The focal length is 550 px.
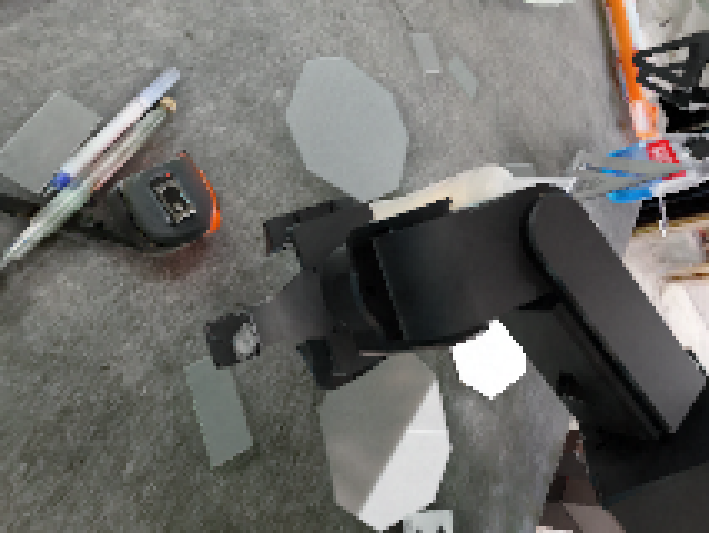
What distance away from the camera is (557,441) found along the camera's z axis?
65.4 centimetres

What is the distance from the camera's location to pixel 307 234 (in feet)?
1.148

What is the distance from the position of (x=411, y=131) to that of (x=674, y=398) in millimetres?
390

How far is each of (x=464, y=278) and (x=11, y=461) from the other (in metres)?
0.276

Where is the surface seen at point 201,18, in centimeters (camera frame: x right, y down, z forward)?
(-12.9, -21.4, 45.9)

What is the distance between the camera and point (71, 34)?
391mm

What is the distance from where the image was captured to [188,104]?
43.7 centimetres

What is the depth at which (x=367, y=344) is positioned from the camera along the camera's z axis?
0.324m

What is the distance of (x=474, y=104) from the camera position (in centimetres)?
68.7

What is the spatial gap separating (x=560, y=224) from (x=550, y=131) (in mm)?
582

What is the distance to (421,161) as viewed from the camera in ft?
1.969

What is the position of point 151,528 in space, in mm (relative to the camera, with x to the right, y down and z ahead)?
(-127, 164, 369)

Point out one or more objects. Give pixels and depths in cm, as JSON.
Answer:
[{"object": "white marker pen", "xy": [131, 114], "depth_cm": 39.6}, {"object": "grey glass octagon", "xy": [367, 131], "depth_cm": 55.3}, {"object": "black orange tape measure", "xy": [164, 224], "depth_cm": 37.2}]

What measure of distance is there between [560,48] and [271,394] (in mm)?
765

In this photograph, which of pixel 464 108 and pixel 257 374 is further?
pixel 464 108

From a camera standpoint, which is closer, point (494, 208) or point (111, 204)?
point (494, 208)

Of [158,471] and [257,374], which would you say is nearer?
[158,471]

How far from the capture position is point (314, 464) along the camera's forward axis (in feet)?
1.475
